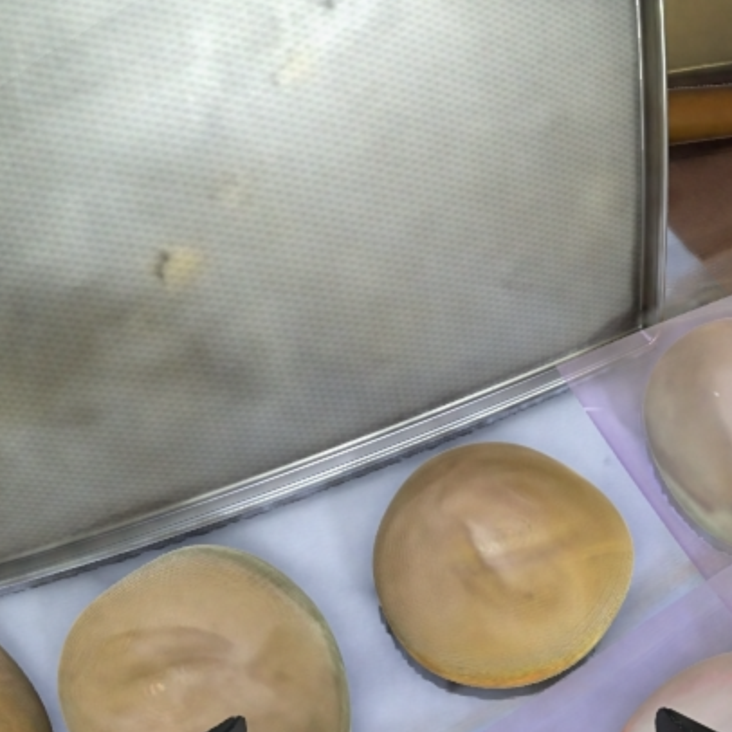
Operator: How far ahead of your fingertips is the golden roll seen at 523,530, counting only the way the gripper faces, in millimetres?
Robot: 116 millimetres
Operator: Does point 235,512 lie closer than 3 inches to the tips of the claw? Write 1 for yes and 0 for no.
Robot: 0
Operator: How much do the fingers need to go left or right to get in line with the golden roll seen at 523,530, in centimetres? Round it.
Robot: 3 centimetres right
